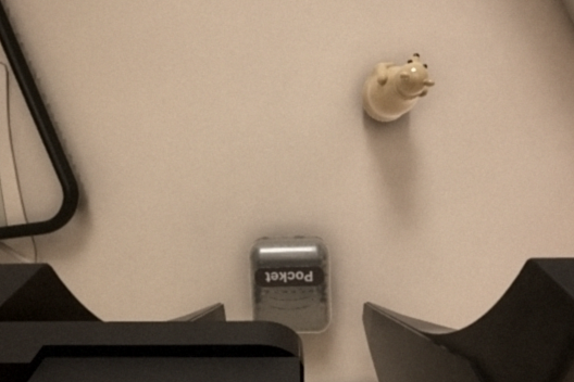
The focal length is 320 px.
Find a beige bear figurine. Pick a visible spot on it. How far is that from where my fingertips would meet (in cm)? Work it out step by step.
Where the fingertips would meet: at (293, 311), depth ≈ 15.0 cm
Beige bear figurine: at (395, 83), depth ≈ 12.5 cm
Forward = object depth - fingertip depth = 12.5 - 15.0 = -2.5 cm
Right of the fingertips ≈ 4.0 cm
Down from the fingertips ≈ -10.2 cm
Straight-line distance = √(forward² + right² + down²) = √((-2.5)² + 4.0² + (-10.2)²) = 11.2 cm
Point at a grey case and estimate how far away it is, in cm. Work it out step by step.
Location: (276, 288)
Edge pixels: (250, 285), (330, 283)
Apparent span = √((330 - 250)² + (285 - 283)²) = 80 px
Actual span ≈ 3.9 cm
Depth = focal length · actual span / apparent span = 320 · 3.9 / 80 = 15.6 cm
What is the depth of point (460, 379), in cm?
6.6
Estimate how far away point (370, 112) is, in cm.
15.3
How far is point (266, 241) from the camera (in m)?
0.16
